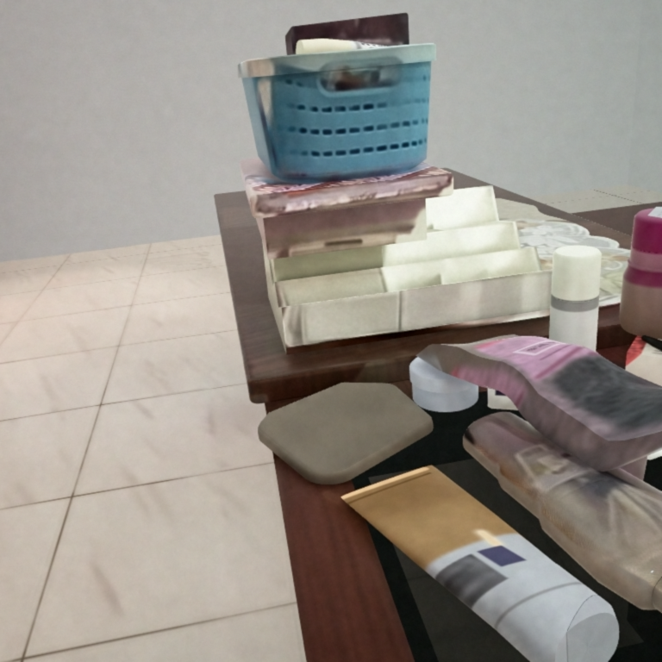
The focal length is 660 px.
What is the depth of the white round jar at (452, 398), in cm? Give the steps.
Actual size ≈ 5.1 cm
Opposite edges: (412, 397), (477, 399)
Size in pixels = √((477 - 412)² + (399 - 397)²) = 65 px
Distance from the camera = focal length × actual size / size in pixels = 660 × 5.1 / 65 = 51.8 cm
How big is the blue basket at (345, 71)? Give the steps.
Actual size ≈ 16.3 cm
Opposite edges: (248, 111), (429, 89)
Size in pixels = √((429 - 248)² + (111 - 89)²) = 182 px
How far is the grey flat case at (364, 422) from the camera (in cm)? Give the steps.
Actual size ≈ 11.3 cm
Opposite edges: (280, 458), (414, 402)
Size in pixels = √((414 - 280)² + (458 - 402)²) = 145 px
Distance from the camera = focal length × actual size / size in pixels = 660 × 11.3 / 145 = 51.4 cm
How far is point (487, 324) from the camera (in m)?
0.63
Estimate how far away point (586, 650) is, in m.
0.28
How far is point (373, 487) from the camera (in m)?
0.43
